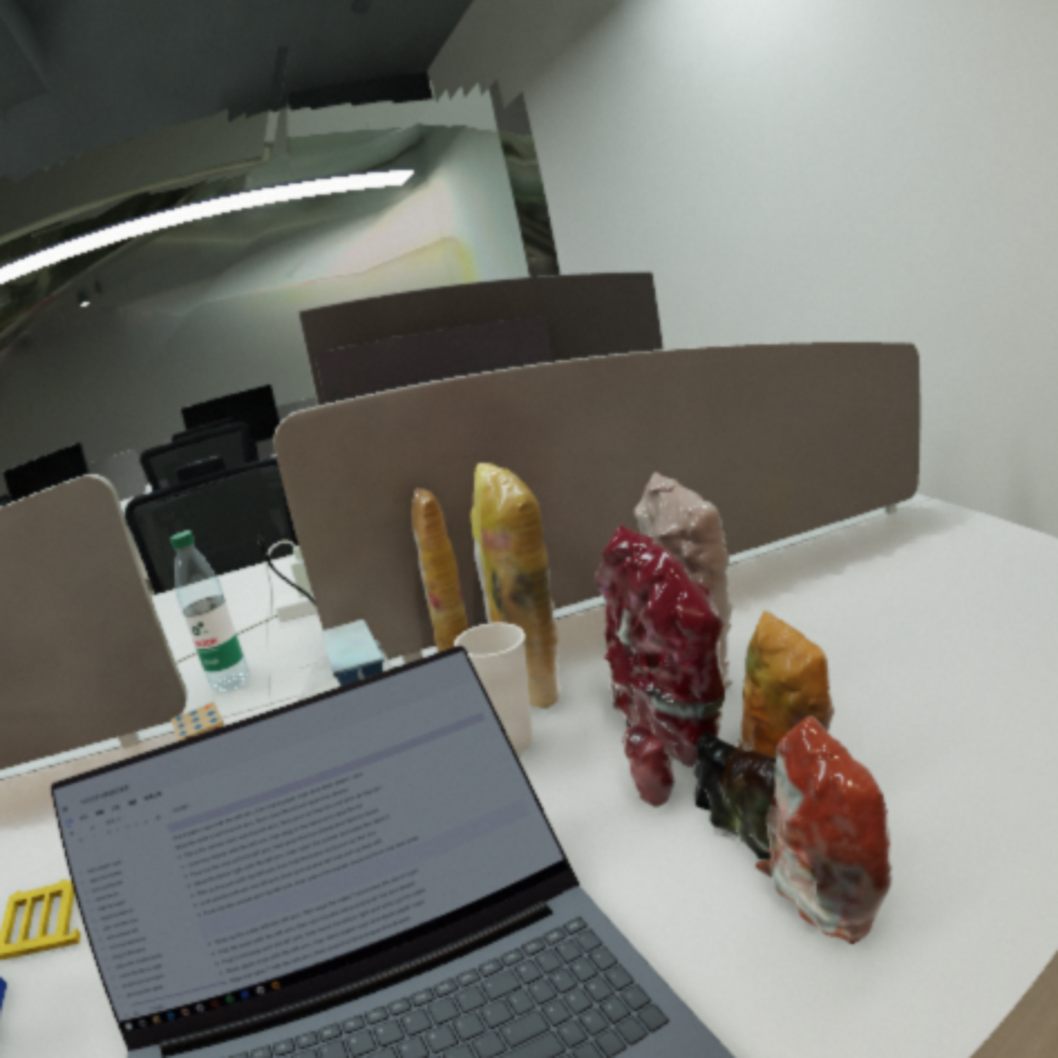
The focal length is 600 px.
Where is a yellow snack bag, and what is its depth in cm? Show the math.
Position in the image: (504, 596)
Opposite edges: (496, 465), (536, 706)
Size in pixels = √((536 − 496)² + (706 − 465)²) = 244 px
Actual size ≈ 25.5 cm
Depth = focal length × actual size ÷ size in pixels = 600 × 25.5 ÷ 244 = 62.7 cm
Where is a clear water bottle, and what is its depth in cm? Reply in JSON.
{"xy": [204, 611], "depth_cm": 75.3}
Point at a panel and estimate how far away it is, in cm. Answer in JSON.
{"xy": [3, 942], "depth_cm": 39.2}
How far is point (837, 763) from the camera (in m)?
0.30
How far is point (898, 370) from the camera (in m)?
0.86
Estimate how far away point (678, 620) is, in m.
0.45
